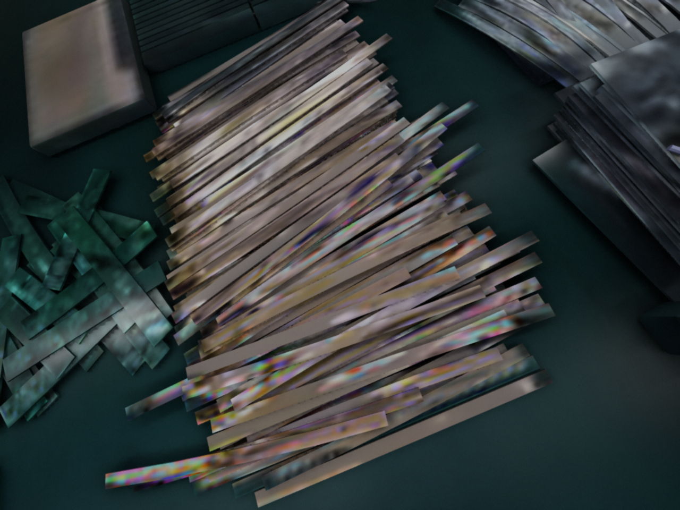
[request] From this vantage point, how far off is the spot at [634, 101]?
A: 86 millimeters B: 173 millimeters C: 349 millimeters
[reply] B
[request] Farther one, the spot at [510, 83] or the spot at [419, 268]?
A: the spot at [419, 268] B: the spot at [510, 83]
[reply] B
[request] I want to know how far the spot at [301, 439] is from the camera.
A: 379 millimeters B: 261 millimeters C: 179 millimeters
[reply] C
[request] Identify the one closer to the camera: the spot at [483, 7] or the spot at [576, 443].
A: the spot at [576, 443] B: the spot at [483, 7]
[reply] A
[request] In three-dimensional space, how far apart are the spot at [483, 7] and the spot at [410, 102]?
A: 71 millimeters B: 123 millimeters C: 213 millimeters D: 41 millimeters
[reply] B
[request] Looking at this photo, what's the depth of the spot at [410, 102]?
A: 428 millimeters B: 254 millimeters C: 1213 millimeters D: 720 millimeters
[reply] B
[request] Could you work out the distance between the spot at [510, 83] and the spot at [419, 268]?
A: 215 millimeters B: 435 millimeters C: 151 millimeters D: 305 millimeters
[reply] A
